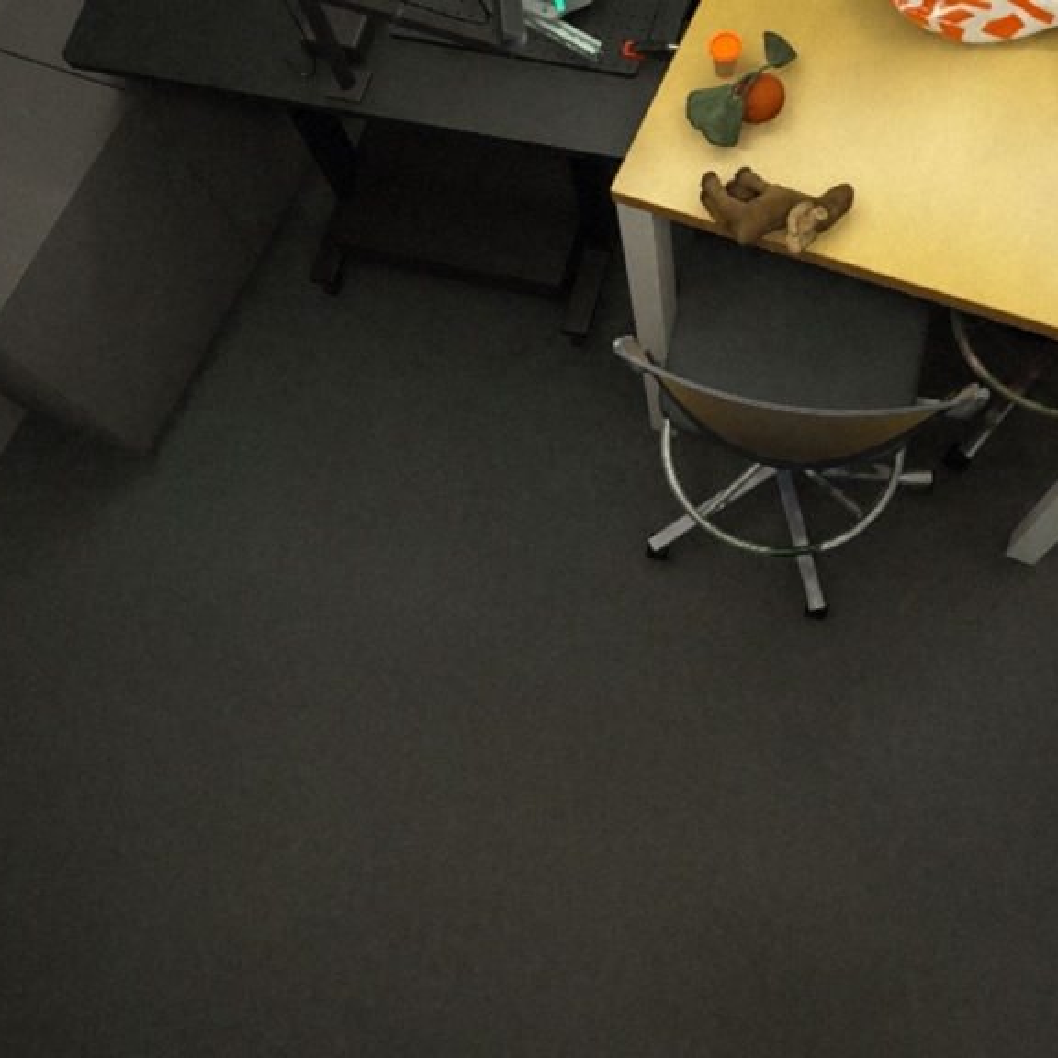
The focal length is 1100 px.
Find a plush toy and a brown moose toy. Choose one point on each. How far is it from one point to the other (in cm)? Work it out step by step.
Plush toy: at (750, 103), depth ≈ 166.0 cm
Brown moose toy: at (755, 204), depth ≈ 161.2 cm
Offset in the image plane ≈ 16.6 cm
Depth offset = 166.0 - 161.2 = 4.8 cm
Total distance = √(offset in the image plane² + depth offset²) = √(16.6² + 4.8²) = 17.3 cm
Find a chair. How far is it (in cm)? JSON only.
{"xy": [799, 360], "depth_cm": 184.5}
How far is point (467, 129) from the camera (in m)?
1.887
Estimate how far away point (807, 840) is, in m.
2.320
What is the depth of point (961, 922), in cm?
223.2
